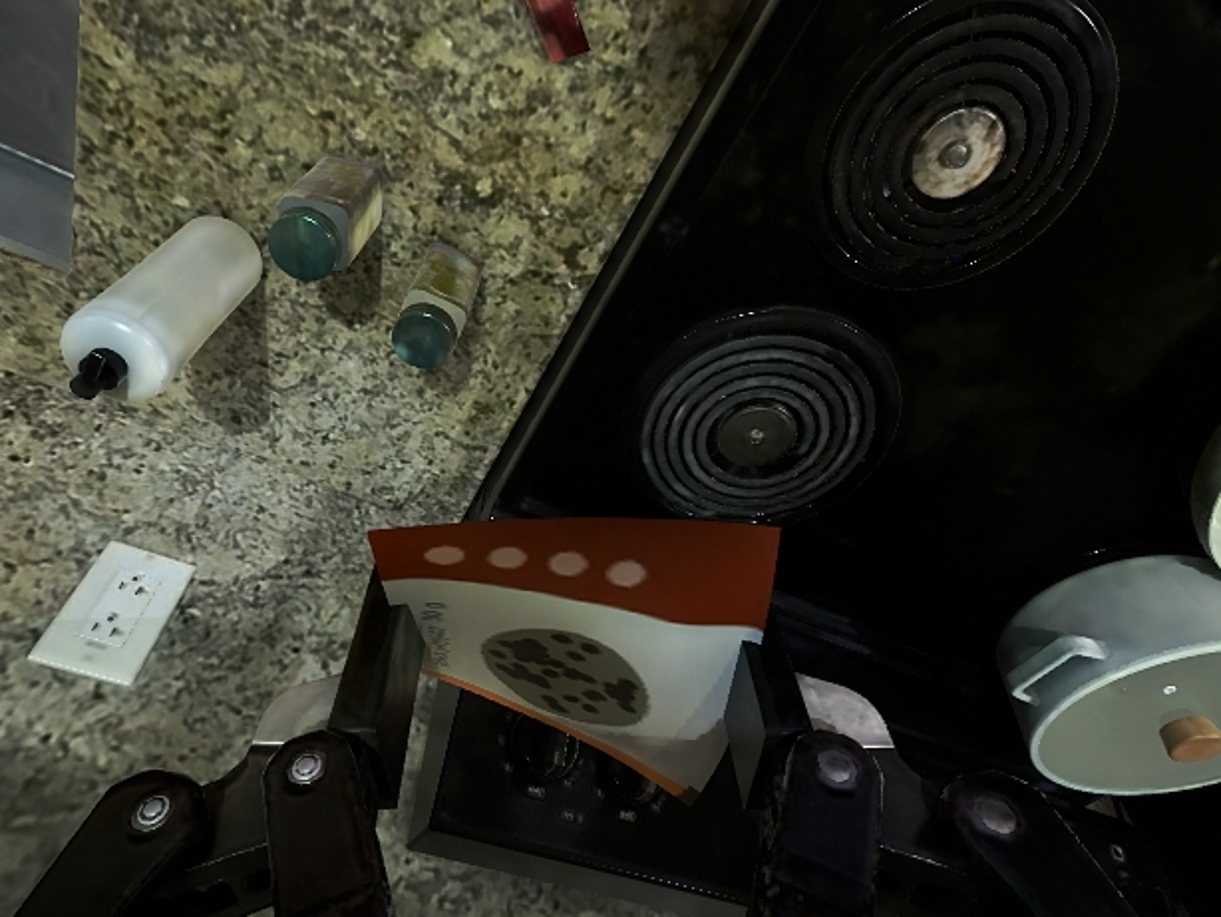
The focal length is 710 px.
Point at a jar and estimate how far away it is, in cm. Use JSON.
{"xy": [341, 207], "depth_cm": 45.6}
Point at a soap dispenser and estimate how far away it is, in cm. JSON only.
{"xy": [130, 366], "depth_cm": 43.1}
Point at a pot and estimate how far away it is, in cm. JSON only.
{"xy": [1206, 609], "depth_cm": 58.1}
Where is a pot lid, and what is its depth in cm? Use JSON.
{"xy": [1196, 703], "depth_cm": 60.4}
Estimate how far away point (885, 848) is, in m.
0.092
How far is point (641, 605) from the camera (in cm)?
11.2
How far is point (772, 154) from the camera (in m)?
0.454
